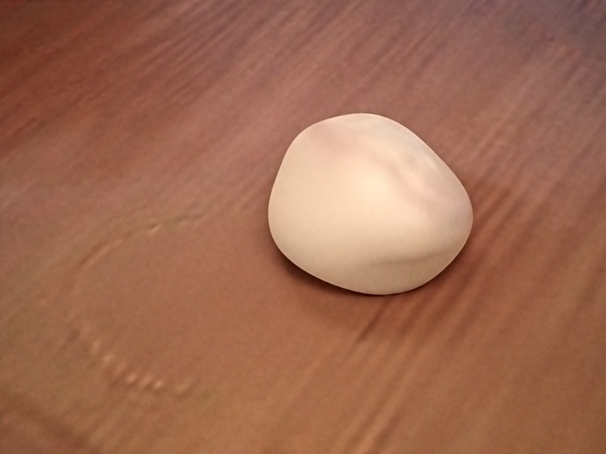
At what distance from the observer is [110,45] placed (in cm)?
33.7

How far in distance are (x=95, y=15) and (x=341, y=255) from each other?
0.18 m

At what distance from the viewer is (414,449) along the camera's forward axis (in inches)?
8.02

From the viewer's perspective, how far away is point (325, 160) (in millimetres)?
227

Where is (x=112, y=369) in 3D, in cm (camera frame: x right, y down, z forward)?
(-4.6, 3.5, 22.8)

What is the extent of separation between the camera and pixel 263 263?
24.9 centimetres

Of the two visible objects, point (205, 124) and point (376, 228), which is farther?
point (205, 124)

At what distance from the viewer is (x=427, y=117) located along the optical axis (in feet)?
0.94

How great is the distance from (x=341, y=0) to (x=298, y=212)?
14.1cm

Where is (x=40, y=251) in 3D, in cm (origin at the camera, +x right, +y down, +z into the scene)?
(-7.3, 0.7, 26.1)

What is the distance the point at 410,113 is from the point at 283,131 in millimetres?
40

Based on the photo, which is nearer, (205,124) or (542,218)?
(542,218)

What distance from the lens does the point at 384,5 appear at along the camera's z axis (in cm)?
33.7

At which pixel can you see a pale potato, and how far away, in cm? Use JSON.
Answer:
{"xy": [403, 229], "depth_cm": 21.6}

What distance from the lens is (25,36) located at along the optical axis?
347 mm

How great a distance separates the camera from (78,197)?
27.7 centimetres

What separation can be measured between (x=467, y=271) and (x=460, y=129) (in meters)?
0.06

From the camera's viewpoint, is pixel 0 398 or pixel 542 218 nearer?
pixel 0 398
